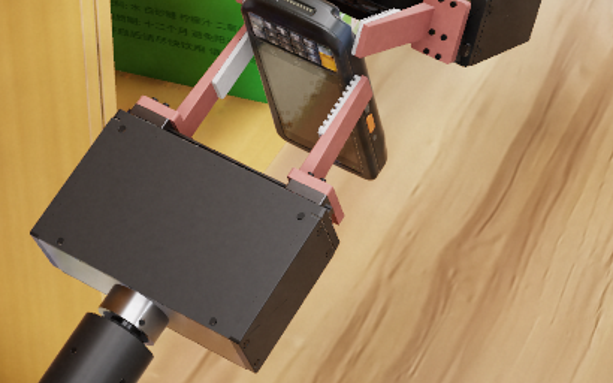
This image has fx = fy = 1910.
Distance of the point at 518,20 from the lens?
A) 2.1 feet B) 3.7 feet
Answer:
B
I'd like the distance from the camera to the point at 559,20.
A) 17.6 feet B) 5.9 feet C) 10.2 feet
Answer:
B
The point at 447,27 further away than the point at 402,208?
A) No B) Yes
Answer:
A
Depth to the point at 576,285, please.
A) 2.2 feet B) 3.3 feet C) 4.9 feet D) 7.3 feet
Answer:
C
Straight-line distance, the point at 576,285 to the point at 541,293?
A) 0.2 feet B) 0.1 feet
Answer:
B
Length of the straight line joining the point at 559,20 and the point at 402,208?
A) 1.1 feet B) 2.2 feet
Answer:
A
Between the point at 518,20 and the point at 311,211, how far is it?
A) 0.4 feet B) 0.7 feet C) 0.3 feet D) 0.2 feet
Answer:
B
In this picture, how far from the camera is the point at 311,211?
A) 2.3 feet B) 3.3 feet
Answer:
B
